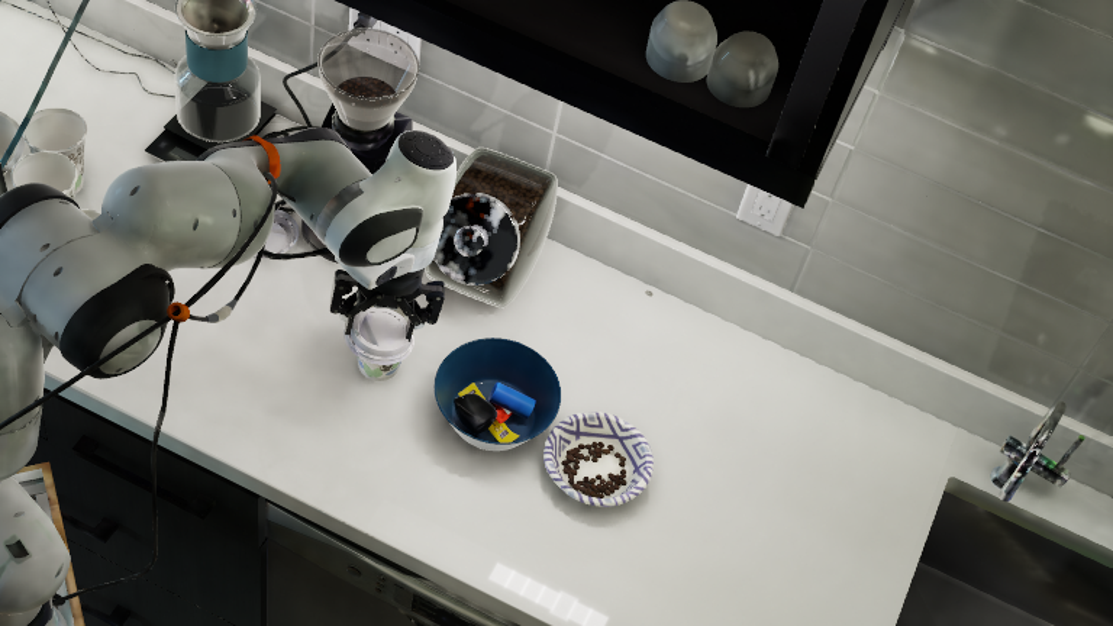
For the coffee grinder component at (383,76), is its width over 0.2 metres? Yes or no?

No

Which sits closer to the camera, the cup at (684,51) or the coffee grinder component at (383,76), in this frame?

The cup

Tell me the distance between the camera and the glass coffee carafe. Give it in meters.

2.32 metres

